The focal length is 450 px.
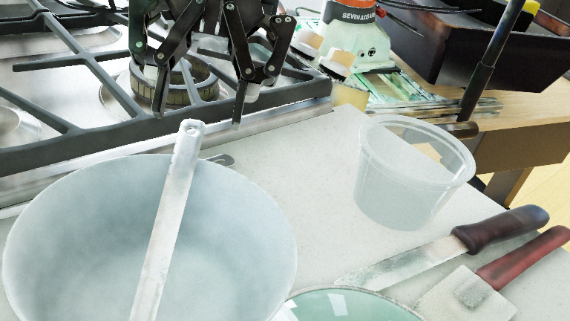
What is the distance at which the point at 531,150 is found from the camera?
1.371 metres

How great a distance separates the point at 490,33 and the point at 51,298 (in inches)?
38.68

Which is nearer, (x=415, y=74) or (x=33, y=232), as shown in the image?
(x=33, y=232)

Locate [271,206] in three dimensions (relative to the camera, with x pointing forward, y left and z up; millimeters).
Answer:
(343, 10, -34)

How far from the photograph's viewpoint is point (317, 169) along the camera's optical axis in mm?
499

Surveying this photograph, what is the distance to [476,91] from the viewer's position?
39.43 inches

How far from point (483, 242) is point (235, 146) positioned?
0.271 meters

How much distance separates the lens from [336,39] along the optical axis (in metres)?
1.050

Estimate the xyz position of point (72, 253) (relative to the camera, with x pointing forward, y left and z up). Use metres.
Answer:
(0.337, 0.157, -0.069)

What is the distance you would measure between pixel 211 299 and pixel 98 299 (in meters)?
0.080

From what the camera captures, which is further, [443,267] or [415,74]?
[415,74]

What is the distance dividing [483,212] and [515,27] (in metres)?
0.775

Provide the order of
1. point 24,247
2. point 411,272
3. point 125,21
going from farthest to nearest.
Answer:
point 125,21, point 411,272, point 24,247

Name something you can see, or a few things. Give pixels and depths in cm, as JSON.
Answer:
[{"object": "steel ladle", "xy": [149, 310], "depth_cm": 24.8}, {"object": "range knob", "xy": [338, 64], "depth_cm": 65.7}, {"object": "dark handled utensil", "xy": [398, 268], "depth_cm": 39.5}, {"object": "clear plastic container", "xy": [399, 193], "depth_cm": 41.0}, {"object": "scraper", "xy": [465, 290], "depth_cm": 38.5}]

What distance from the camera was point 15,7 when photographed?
66.7 cm

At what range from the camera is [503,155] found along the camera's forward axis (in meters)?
1.333

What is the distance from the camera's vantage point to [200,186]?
1.222 feet

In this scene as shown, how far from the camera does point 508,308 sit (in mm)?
381
